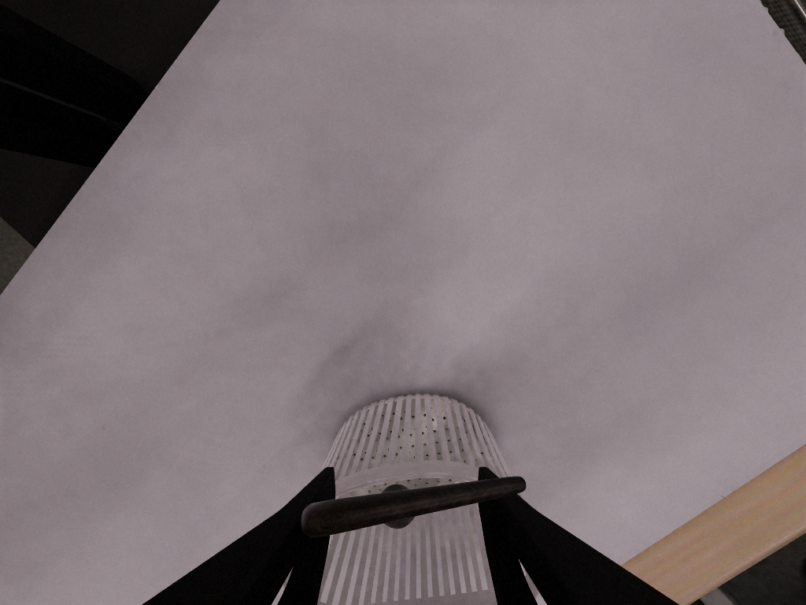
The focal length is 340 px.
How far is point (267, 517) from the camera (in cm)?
28.7
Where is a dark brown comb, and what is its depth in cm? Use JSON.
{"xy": [401, 504], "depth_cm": 6.5}
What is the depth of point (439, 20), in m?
0.209
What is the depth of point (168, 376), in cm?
26.6
